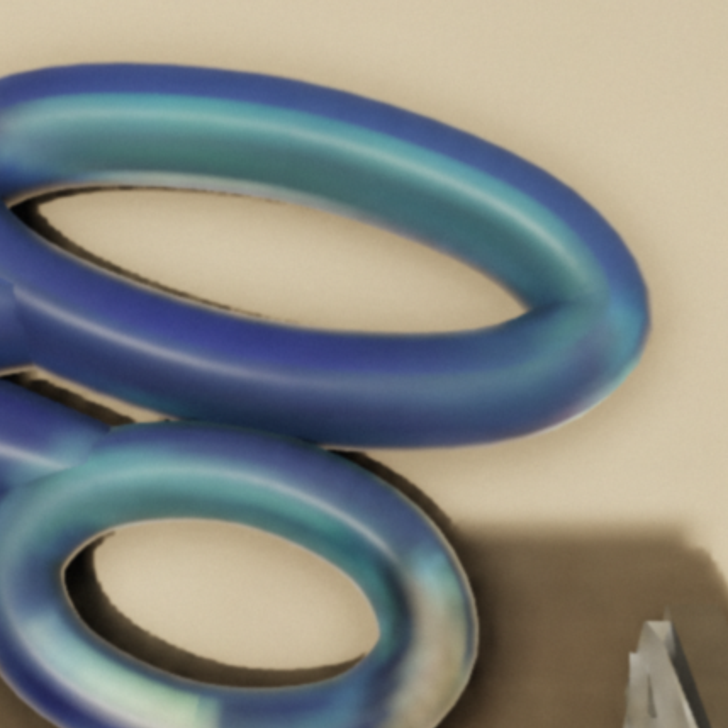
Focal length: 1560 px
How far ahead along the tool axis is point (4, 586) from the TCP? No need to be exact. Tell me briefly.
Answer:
Roughly 2 centimetres.
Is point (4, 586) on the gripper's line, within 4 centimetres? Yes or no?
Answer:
yes
